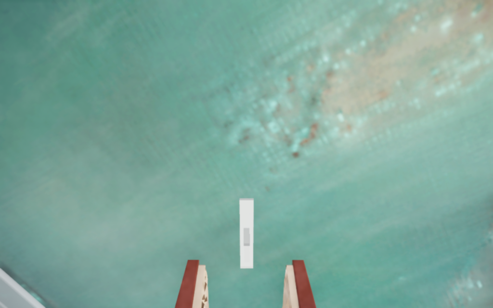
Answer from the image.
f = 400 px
Robot, how far forward along the gripper's pointing direction is the white rectangular strip from your fingertips?
1.1 in
the move, not forward, that aims the claw at the white rectangular strip?
0.0 in to the right and 0.1 in up
